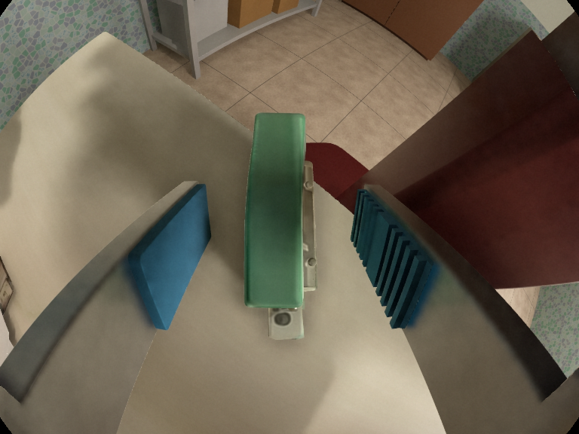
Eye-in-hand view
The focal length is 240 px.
The depth of the mint green hole punch at <276, 205> is 74 mm.
The distance between the camera and point <476, 157> comes out to 98 mm.
Looking through the camera, point <41, 160> is about 99 mm away.
